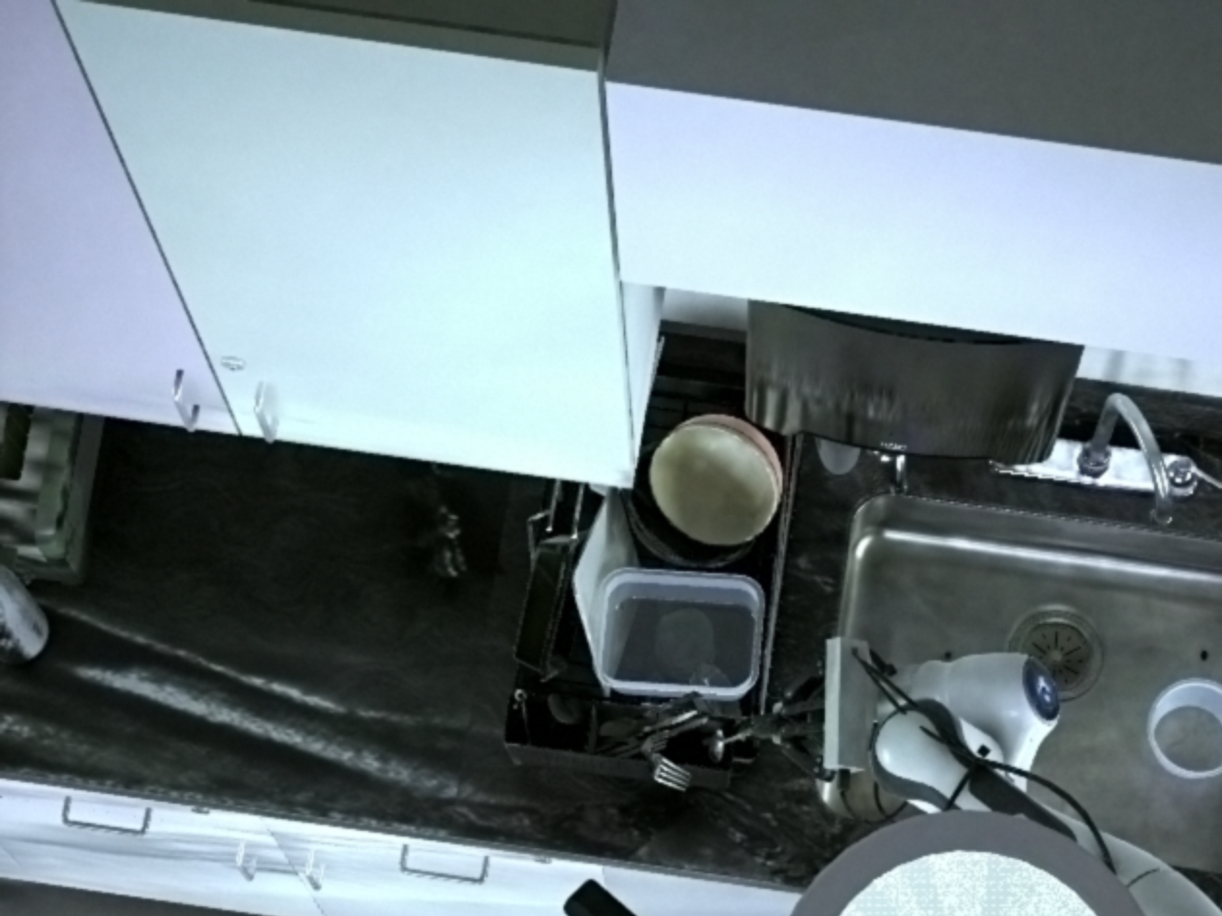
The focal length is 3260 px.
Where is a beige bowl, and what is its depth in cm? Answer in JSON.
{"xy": [692, 473], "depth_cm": 364.3}
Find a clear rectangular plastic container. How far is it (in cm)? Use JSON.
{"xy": [686, 647], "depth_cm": 359.4}
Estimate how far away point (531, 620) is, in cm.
350.6
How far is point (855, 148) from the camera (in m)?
2.422
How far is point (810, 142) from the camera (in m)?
2.424
